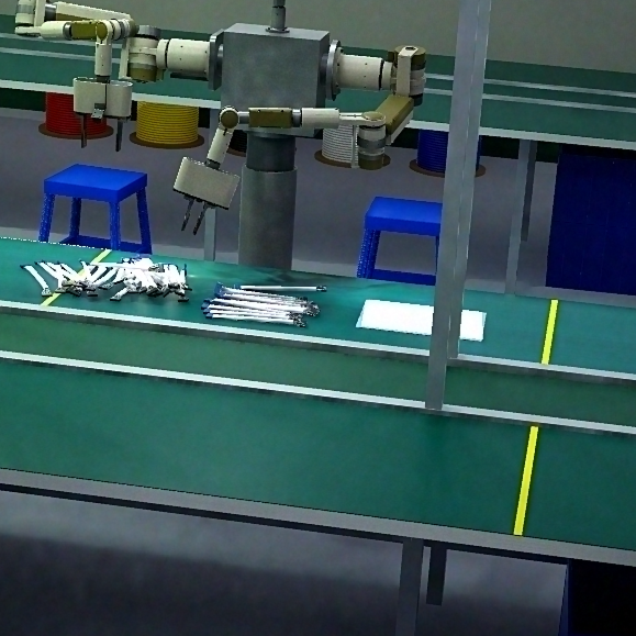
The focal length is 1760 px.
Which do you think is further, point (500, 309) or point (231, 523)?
point (231, 523)

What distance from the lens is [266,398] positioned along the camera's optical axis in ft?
12.448

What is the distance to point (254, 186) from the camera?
4.937 meters

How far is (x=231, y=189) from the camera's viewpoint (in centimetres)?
450.8

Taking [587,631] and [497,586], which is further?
[497,586]

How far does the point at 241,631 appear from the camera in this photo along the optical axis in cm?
432.8

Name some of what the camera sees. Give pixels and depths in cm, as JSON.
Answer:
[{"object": "white paper sheets", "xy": [371, 315], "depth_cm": 436.5}, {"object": "white cable", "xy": [151, 283], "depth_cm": 440.3}]

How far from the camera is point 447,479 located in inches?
135.33

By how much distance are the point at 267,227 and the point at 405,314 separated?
0.721m

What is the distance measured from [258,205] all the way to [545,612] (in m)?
1.379

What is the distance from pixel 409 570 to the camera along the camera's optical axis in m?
3.630

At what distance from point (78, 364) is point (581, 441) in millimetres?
1113

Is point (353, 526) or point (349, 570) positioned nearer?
point (353, 526)

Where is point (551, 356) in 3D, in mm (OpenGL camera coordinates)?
(556, -91, -4170)

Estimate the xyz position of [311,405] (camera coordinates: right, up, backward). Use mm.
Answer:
(-14, -188, -3767)

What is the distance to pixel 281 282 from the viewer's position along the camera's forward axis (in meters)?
4.591

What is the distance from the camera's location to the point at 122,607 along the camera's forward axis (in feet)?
14.447

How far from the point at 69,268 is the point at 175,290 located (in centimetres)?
32.0
